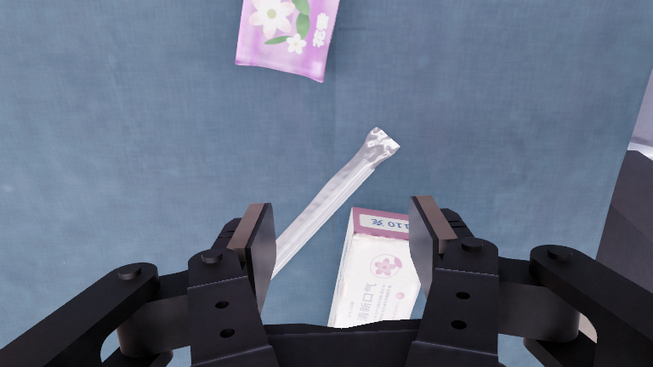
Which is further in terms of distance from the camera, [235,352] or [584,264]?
[584,264]

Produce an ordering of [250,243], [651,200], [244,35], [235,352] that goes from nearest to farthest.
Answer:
1. [235,352]
2. [250,243]
3. [244,35]
4. [651,200]

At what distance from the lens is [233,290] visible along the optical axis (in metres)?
0.089

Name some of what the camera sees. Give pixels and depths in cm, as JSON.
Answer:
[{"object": "clear plastic tube", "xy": [301, 231], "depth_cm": 37.2}]

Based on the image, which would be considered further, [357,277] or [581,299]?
[357,277]

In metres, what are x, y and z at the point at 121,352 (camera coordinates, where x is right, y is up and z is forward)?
(-0.050, -0.041, 0.112)

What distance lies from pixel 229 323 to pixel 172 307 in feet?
0.114

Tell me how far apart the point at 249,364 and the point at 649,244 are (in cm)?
52.2

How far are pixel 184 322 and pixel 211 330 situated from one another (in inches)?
1.44

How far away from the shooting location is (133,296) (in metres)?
0.101

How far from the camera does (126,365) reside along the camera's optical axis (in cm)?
10.7

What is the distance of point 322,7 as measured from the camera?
268mm

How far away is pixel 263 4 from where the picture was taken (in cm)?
26.8

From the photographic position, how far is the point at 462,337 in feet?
0.236

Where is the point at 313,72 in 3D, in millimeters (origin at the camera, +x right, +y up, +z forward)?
(-8, 69, 285)

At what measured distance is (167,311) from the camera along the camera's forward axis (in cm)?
10.8

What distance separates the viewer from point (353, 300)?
0.364m
